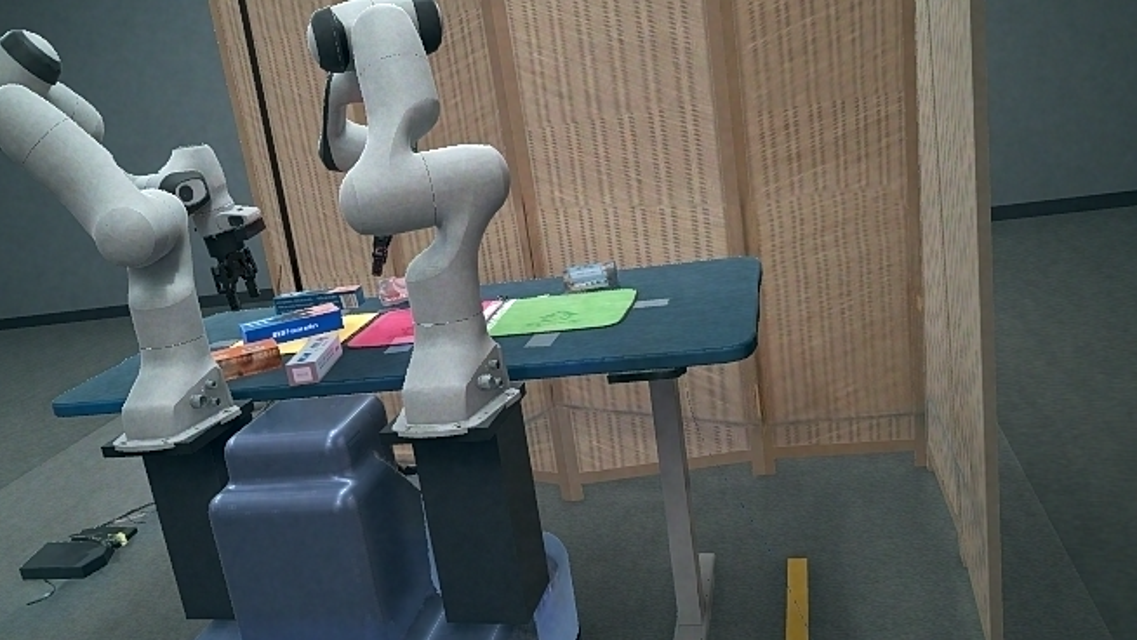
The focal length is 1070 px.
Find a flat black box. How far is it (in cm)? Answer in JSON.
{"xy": [87, 555], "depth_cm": 319.3}
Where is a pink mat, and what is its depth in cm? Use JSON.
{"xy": [393, 326], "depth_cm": 229.4}
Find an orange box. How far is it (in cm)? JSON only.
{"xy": [251, 362], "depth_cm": 210.1}
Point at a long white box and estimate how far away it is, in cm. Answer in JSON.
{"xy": [305, 364], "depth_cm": 195.9}
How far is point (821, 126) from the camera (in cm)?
270.8
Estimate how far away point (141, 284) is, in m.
1.762
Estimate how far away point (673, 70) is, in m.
2.738
